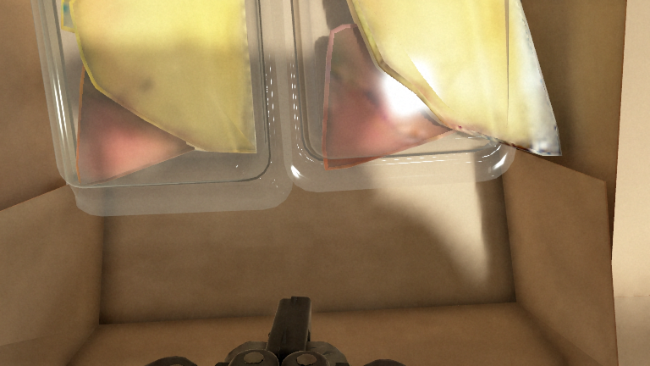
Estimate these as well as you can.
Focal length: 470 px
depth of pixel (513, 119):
16.7cm.
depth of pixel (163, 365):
11.6cm.
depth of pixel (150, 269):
23.4cm.
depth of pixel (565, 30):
16.8cm.
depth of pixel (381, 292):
23.5cm.
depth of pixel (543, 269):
19.2cm.
